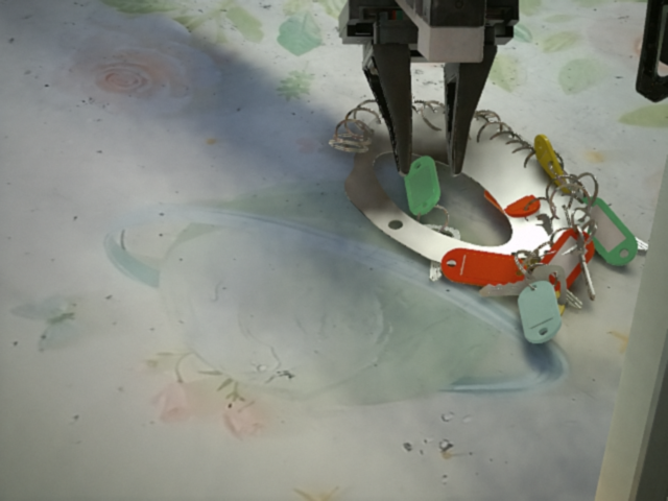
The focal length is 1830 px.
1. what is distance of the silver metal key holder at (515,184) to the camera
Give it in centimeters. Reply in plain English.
It's 110.4 centimeters away.
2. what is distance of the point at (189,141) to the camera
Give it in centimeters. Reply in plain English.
It's 114.1 centimeters away.
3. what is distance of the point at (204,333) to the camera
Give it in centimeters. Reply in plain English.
It's 100.6 centimeters away.
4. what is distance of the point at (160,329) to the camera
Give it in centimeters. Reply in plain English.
It's 100.7 centimeters away.
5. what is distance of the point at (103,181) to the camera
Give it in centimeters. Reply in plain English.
It's 110.5 centimeters away.
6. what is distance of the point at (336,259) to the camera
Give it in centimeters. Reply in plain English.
It's 106.2 centimeters away.
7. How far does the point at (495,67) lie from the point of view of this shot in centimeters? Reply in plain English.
Approximately 122.5 centimeters.
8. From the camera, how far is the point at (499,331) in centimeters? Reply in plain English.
Its depth is about 102.2 centimeters.
